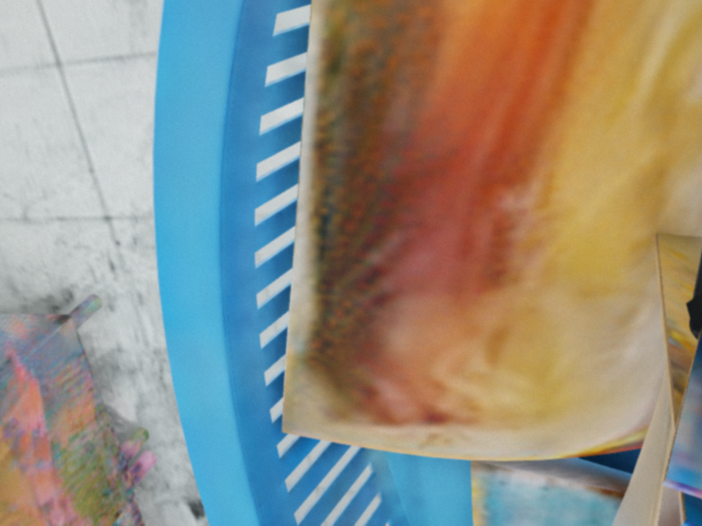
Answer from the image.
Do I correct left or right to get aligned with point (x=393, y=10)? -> right
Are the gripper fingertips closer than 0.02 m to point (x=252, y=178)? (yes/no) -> no
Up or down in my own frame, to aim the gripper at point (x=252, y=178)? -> down
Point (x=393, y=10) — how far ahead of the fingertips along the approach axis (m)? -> 0.035 m
